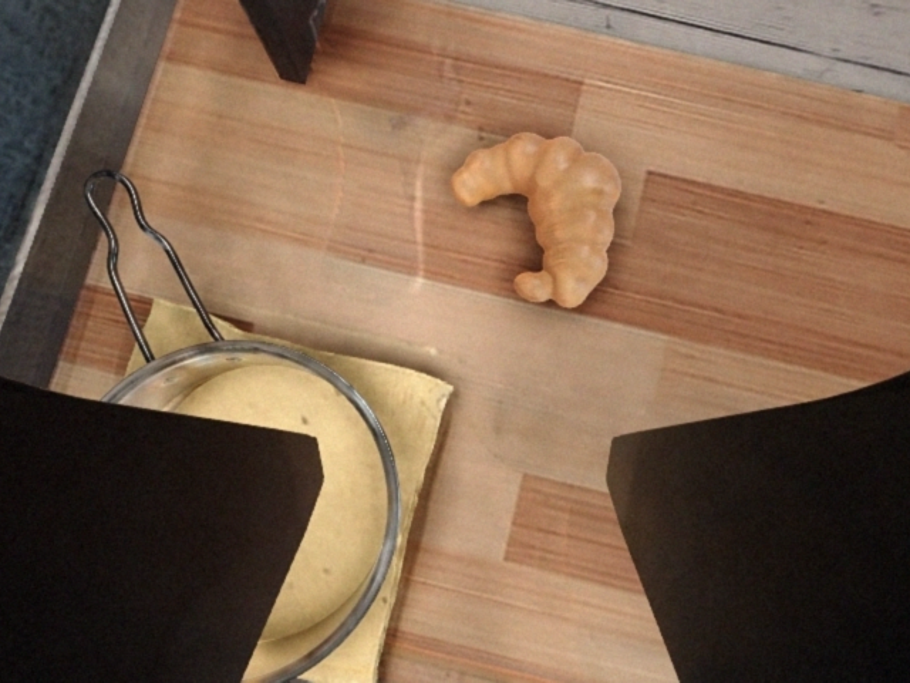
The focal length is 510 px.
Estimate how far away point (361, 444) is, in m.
0.172
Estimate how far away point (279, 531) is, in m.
0.085
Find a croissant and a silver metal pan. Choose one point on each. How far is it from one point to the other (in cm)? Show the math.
Croissant: at (563, 205), depth: about 16.7 cm
Silver metal pan: at (195, 366), depth: about 15.8 cm
Gap across the image: about 12.6 cm
Depth gap = 16.7 - 15.8 = 0.9 cm
Distance = sqrt(gap across the image^2 + depth gap^2) = sqrt(12.6^2 + 0.9^2) = 12.6 cm
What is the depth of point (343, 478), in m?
0.171
